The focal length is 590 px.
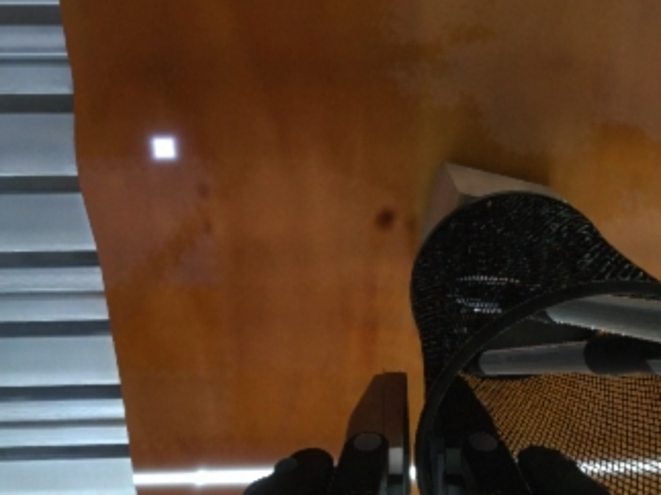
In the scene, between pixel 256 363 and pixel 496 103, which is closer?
pixel 496 103

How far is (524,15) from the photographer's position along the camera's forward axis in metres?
0.27

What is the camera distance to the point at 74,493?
37.6 cm

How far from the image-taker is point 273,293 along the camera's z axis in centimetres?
32.2

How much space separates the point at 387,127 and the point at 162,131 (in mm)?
110

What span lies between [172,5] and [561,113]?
0.625 ft

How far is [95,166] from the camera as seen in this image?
0.30m

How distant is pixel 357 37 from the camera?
10.82 inches

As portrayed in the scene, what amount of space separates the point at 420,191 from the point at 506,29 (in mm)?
87

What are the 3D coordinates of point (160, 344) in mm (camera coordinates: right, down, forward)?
(-91, 53, 337)

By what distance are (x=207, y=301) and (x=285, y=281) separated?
43mm

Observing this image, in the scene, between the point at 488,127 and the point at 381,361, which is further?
the point at 381,361

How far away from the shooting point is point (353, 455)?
0.412 feet

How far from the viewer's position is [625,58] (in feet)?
0.88

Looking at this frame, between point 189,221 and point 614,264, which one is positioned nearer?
point 614,264

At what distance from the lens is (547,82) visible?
275 mm

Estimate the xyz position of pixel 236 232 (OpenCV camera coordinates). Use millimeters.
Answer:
(-47, -8, 312)
